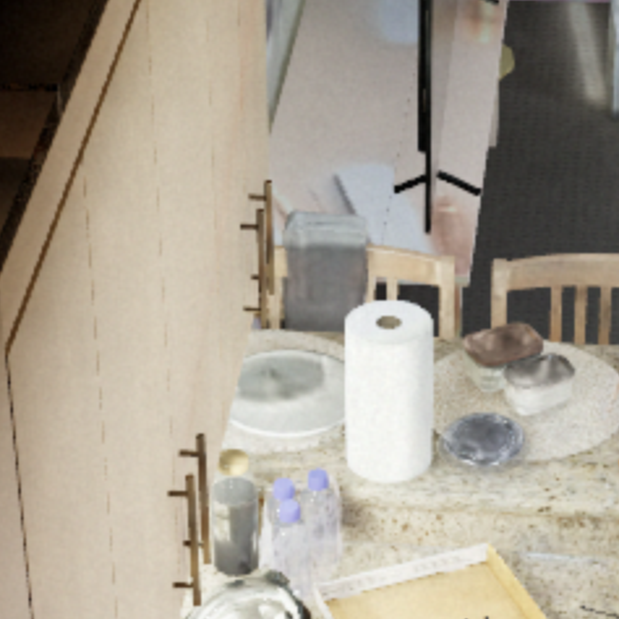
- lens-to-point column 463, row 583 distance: 4.7 metres.
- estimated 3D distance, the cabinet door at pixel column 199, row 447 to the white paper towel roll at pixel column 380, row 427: 1.1 metres.
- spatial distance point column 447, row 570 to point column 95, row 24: 1.9 metres.
